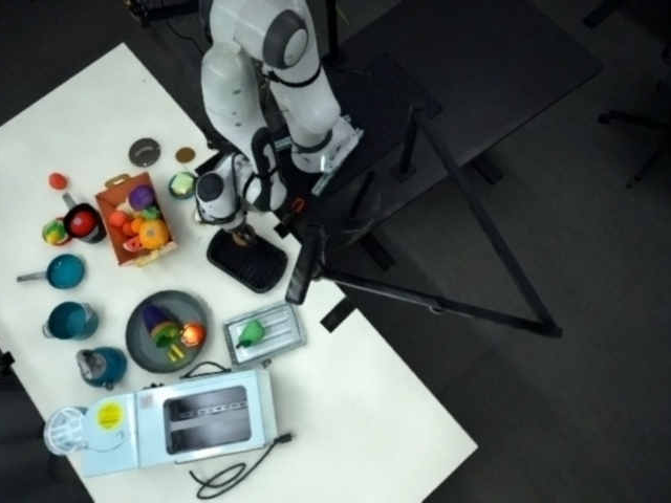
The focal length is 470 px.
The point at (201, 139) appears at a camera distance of 1.61 m.
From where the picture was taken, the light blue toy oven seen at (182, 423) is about 1.18 m away.
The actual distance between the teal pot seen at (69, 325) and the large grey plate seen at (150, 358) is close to 0.29 m.
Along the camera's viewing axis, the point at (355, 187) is 1.54 m out.
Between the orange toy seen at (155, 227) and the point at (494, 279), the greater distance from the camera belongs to the point at (494, 279).
